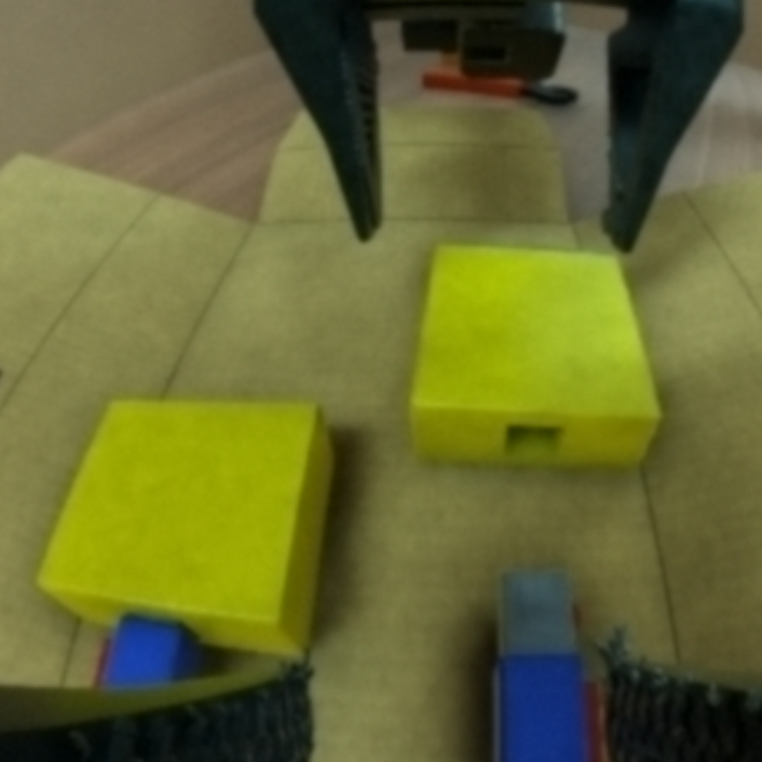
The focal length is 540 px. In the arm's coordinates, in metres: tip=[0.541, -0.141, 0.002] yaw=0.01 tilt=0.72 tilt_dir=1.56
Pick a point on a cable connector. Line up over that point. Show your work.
Cable connector: at (528, 697)
Where the gripper would land: (453, 746)
Error right in the image ≈ 0.013 m
Error up in the image ≈ 0.007 m
Image right, in the arm's axes = (cos(yaw), sin(yaw)) = (cos(0.01), sin(0.01)) = (1.000, 0.010)
Image up, in the arm's axes = (-sin(yaw), cos(yaw)) = (-0.010, 1.000)
Move = error right × image right + error up × image up = 0.013 × (1.000, 0.010) + 0.007 × (-0.010, 1.000) = (0.013, 0.007) m
Target = tip + move = (0.541, -0.141) + (0.013, 0.007) = (0.554, -0.134) m
Distance to move = √(0.013² + 0.007²) = 0.015 m
Already lined up (within 0.02 m)? 0.015 < 0.02, so yes
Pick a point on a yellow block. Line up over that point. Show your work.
Yellow block: at (263, 472)
Where the gripper would land: (453, 746)
Error right in the image ≈ -0.042 m
Error up in the image ≈ 0.052 m
Image right, in the arm's axes = (cos(yaw), sin(yaw)) = (cos(0.01), sin(0.01)) = (1.000, 0.010)
Image up, in the arm's axes = (-sin(yaw), cos(yaw)) = (-0.010, 1.000)
Move = error right × image right + error up × image up = -0.042 × (1.000, 0.010) + 0.052 × (-0.010, 1.000) = (-0.043, 0.052) m
Target = tip + move = (0.541, -0.141) + (-0.043, 0.052) = (0.498, -0.089) m
Distance to move = √((-0.043)² + 0.052²) = 0.067 m
Already lined up (within 0.02 m)? 0.067 ≥ 0.02, so no
